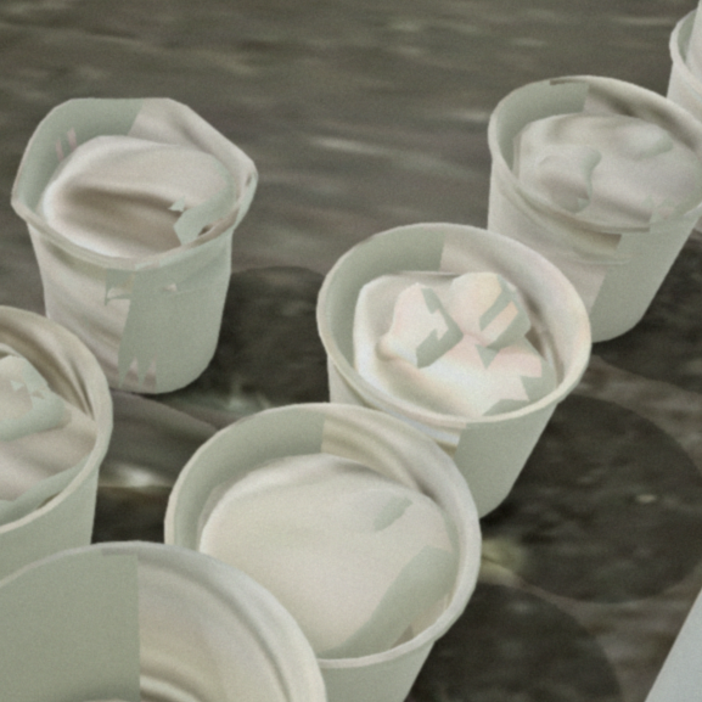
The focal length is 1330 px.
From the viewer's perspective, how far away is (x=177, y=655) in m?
0.225

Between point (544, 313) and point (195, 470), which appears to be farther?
point (544, 313)

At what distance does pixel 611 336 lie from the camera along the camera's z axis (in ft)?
1.158

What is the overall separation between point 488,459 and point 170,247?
8.6cm

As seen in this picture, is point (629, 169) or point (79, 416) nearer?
point (79, 416)

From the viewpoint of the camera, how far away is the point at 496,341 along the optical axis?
284mm

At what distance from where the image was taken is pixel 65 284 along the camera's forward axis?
302mm

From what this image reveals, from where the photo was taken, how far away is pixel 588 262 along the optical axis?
32.4 centimetres

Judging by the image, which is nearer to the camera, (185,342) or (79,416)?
(79,416)

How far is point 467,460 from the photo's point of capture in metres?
0.283

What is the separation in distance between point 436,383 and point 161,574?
88 millimetres

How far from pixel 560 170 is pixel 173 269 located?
9.8 centimetres

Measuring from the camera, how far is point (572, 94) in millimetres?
352

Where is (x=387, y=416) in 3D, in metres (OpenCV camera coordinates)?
(0.007, 0.013, 0.267)

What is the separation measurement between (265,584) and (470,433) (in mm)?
58

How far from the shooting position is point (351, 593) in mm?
242

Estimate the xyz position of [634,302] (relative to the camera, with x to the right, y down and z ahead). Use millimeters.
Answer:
(73, -13, 343)
